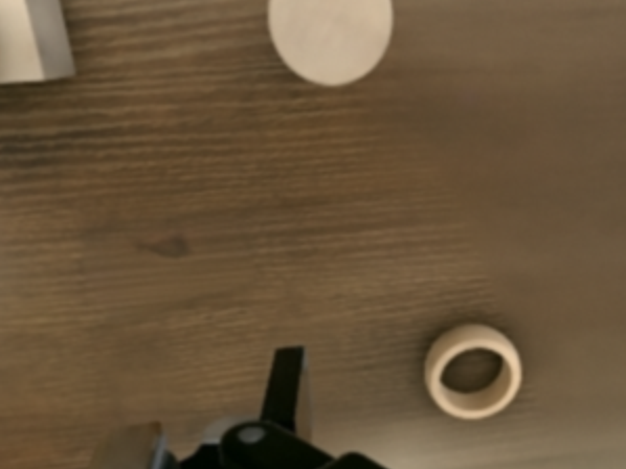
the wooden cylinder located at [342, 5] distance to camera - 6.2 in.
the wooden ring located at [507, 390] compared to the wooden arch block located at [42, 34], nearer - The wooden arch block.
estimated depth of the point at [331, 214] - 10.4 in.
measured depth of the point at [382, 363] - 11.2 in.
the point at [155, 461] camera depth - 4.0 in.
the wooden arch block located at [42, 34] → the wooden ring located at [507, 390] length - 8.7 in.
the point at [53, 212] depth - 10.6 in.
